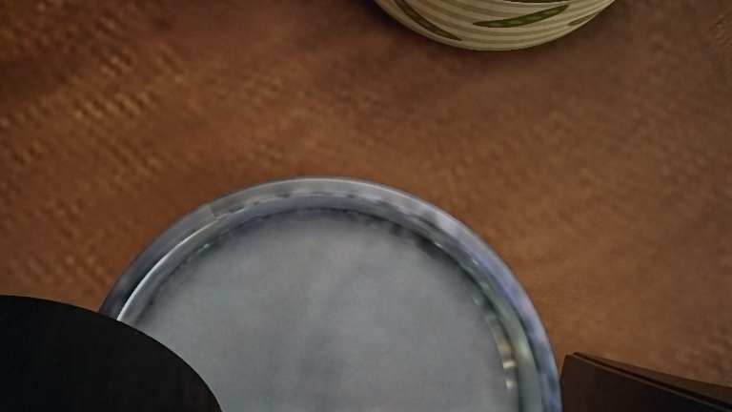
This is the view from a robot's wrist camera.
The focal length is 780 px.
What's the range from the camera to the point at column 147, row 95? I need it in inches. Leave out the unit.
6.4
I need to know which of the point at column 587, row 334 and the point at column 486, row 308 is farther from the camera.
point at column 587, row 334
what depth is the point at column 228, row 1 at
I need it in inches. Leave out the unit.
6.4
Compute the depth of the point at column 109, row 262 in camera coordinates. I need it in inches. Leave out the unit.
6.3
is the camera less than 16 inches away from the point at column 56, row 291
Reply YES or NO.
YES
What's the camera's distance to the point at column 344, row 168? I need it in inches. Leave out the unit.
6.4
